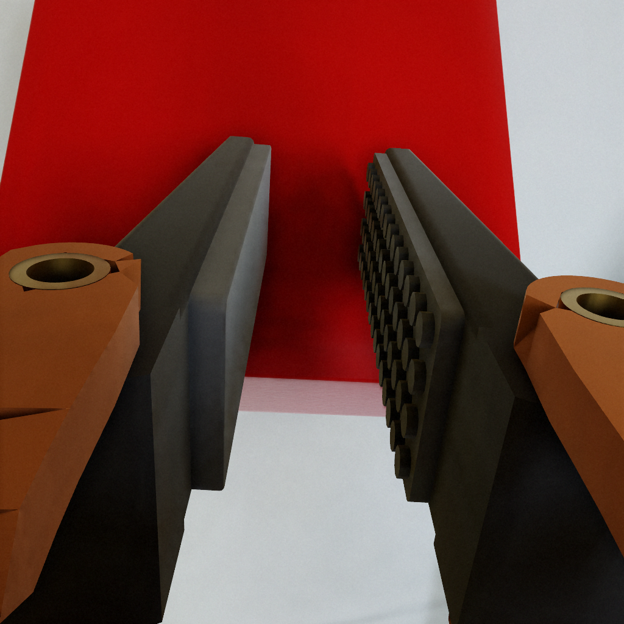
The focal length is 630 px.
Do you think the surface at (553, 322) or the surface at (177, 230) is closer to the camera? The surface at (553, 322)
Determine the additional camera distance of the surface at (511, 94) over the surface at (142, 216). About 11.7 cm
What is the distance between the camera and the surface at (66, 212)? About 11.4 cm
Give me the depth of the surface at (339, 441). About 26.9 cm
If I drew a straight line from the surface at (177, 230) to the surface at (432, 106), how long would it be? About 8.8 cm
Give me the depth of the surface at (432, 106). About 13.3 cm
dist the surface at (142, 216) to the surface at (553, 322)? About 9.1 cm
How far apart, point to point, are the surface at (511, 94) and the surface at (339, 441)? About 15.3 cm
